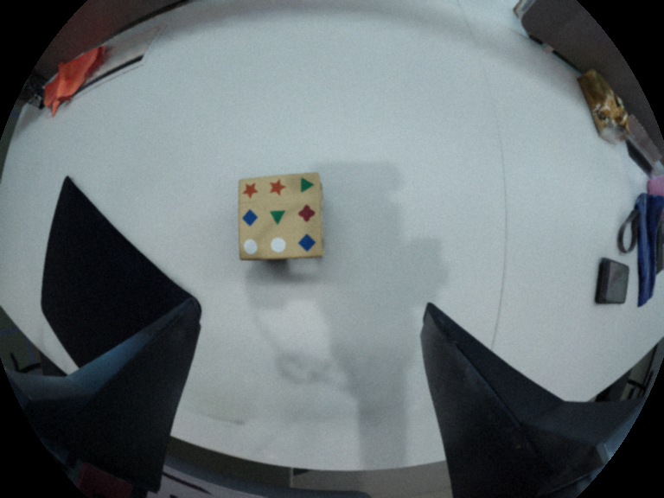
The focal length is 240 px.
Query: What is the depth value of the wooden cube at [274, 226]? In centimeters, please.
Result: 15.5 centimeters
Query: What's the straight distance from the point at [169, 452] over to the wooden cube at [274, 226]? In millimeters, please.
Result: 657 millimeters
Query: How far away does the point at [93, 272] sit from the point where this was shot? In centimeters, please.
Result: 20.7 centimeters
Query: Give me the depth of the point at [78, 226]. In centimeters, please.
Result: 20.7 centimeters
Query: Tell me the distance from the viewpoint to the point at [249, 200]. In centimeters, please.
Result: 15.5 centimeters
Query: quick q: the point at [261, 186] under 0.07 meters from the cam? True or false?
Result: false
